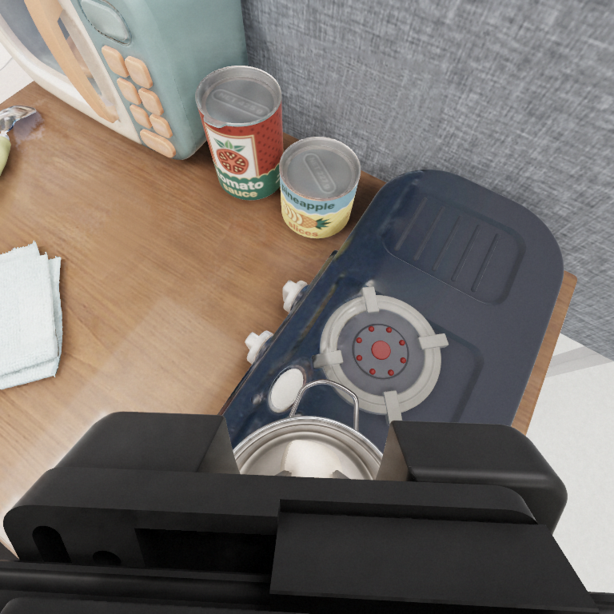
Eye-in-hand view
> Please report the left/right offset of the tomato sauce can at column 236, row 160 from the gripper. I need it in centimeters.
Left: 6.8 centimeters.
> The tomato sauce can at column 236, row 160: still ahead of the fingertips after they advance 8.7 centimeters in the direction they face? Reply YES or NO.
YES.
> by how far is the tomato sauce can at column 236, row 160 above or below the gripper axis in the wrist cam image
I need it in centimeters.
Up: 13.6 centimeters.
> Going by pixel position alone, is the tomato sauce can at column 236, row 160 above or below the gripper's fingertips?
Above.
